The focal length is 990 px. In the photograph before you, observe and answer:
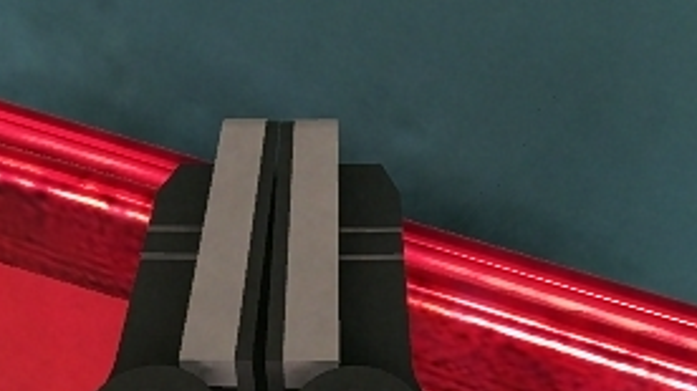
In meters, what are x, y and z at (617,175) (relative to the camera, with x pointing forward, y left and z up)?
(0.187, -0.051, 0.004)

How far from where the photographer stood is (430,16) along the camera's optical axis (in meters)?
0.178

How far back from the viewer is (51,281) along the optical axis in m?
0.150

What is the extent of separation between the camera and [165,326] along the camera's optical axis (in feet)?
0.321

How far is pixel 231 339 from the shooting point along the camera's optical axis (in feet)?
0.301

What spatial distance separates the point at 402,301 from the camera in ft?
0.328

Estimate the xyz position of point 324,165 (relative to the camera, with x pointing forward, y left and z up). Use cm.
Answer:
(10.9, 0.3, 0.3)

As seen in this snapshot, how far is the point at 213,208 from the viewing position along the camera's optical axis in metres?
0.104

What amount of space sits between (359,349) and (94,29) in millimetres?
133

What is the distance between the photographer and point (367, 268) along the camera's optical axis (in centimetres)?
10.3

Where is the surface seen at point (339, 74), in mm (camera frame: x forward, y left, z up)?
(193, 2, 24)

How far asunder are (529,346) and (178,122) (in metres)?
0.114

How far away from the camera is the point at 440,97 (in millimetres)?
189

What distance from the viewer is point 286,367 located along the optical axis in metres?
0.090
